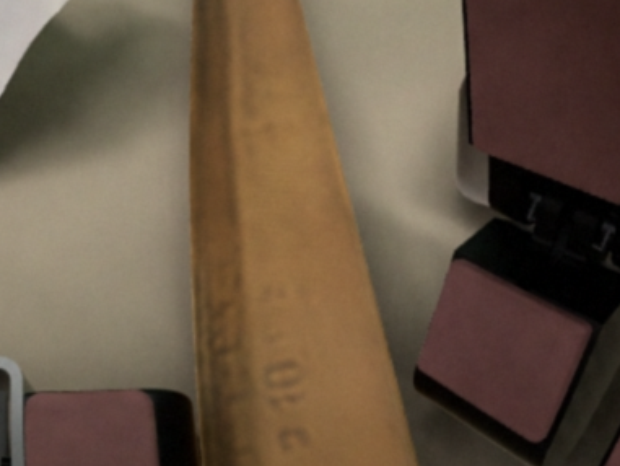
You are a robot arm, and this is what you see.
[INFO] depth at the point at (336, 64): 175 millimeters.
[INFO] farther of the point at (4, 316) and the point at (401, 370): The point at (4, 316).
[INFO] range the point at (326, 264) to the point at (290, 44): 78 millimeters.
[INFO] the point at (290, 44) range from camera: 173 millimeters.
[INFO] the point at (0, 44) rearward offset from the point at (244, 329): 36 millimeters.
